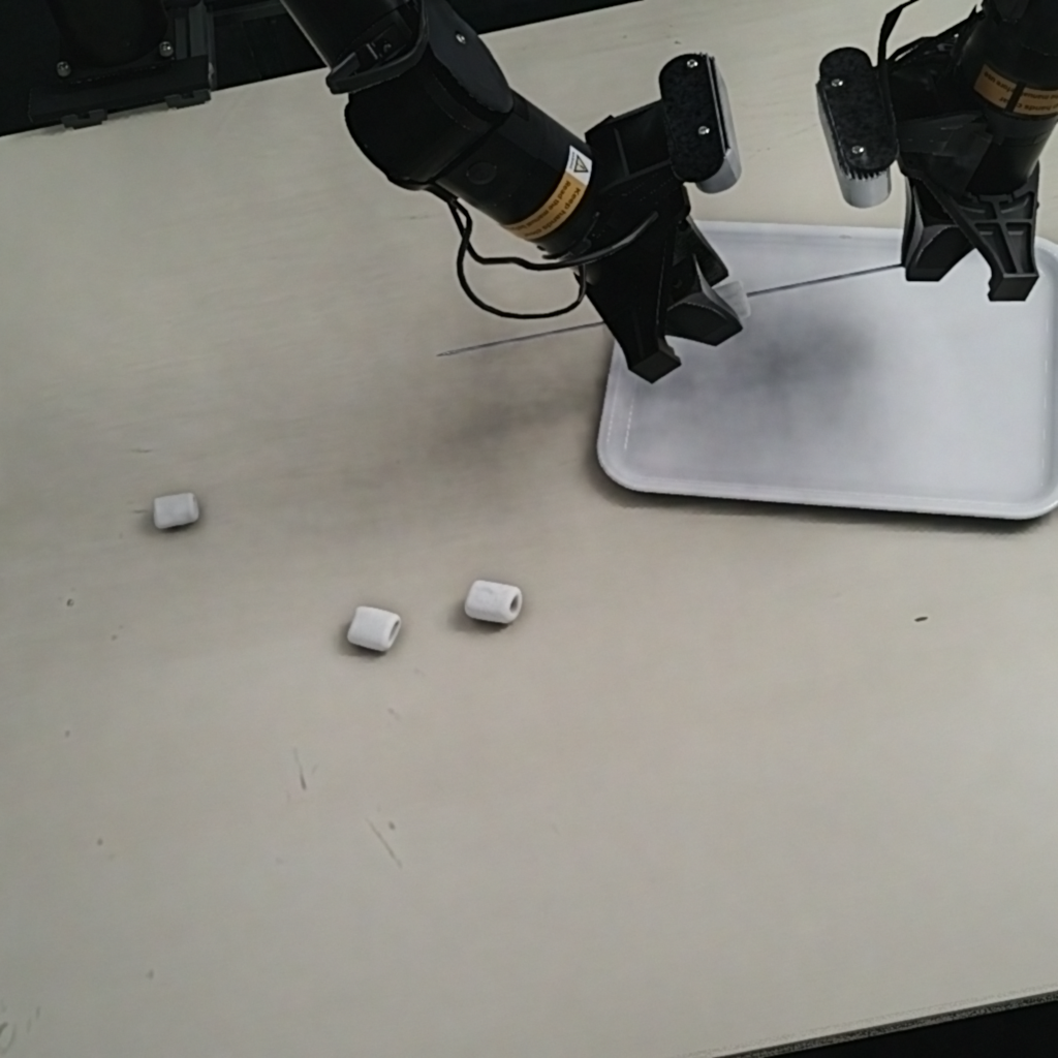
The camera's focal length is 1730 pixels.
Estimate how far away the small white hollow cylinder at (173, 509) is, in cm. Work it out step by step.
Physical size ≈ 2.6 cm
Opposite edges: (154, 513), (198, 506)
Size in pixels = √((198 − 154)² + (513 − 506)²) = 45 px
Depth = focal length × physical size / size in pixels = 1730 × 2.6 / 45 = 100.0 cm
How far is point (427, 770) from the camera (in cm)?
90.2
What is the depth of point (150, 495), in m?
1.015
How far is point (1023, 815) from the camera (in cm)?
84.8
